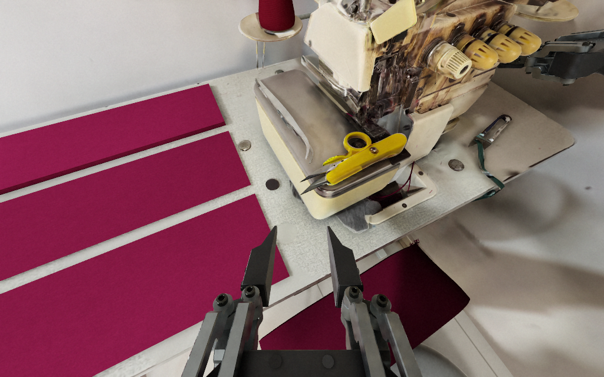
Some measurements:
- nearest pick (the yellow thread snips at (350, 164), the pale yellow cover at (405, 10)): The pale yellow cover.
- farther item, the magenta fabric band at (114, 204) vs point (175, 317): The magenta fabric band at (114, 204).
- farther object (point (403, 119) | point (387, 59)): Point (403, 119).
- distance from camera to point (586, 361): 20.1 in.
- point (191, 62) minus point (394, 156) depth: 9.0 in.
- point (301, 236) depth value: 10.5 in.
